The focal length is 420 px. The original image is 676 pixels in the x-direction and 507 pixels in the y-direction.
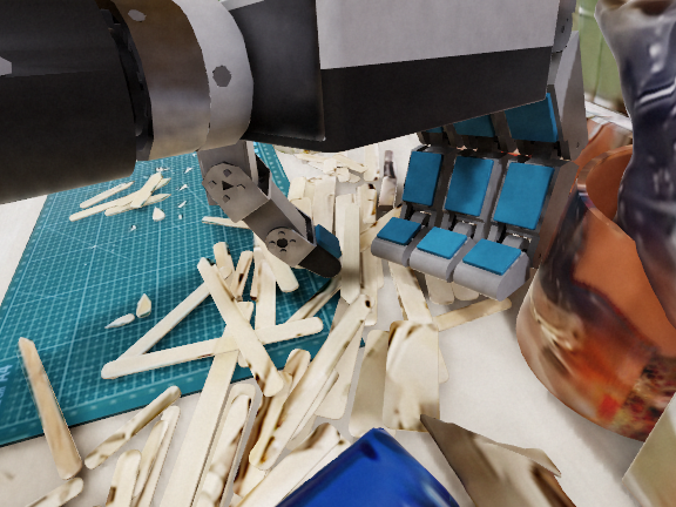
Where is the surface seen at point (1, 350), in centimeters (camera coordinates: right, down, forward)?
(-21.0, 6.1, 25.2)

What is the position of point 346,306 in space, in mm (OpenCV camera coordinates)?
(5, 32, 251)

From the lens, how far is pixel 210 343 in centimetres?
23.7

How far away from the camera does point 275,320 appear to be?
0.822 feet

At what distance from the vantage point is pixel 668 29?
13.9cm

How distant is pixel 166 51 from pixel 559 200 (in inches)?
7.66

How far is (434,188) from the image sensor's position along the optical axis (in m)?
0.255

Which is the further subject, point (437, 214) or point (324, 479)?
point (437, 214)

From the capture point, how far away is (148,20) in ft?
0.311

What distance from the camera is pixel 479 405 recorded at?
8.17 inches

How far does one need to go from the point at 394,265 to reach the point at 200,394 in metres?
0.143

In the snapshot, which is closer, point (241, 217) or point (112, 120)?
point (112, 120)

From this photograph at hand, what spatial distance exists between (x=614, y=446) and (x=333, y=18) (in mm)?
207

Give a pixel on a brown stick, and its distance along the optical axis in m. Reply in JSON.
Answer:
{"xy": [60, 434], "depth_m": 0.205}

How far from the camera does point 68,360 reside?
242 mm

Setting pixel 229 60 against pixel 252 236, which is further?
pixel 252 236

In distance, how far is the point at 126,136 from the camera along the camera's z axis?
0.307ft

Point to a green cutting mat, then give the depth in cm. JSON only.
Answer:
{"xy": [121, 264], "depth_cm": 30.6}

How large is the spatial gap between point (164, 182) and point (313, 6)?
344 millimetres
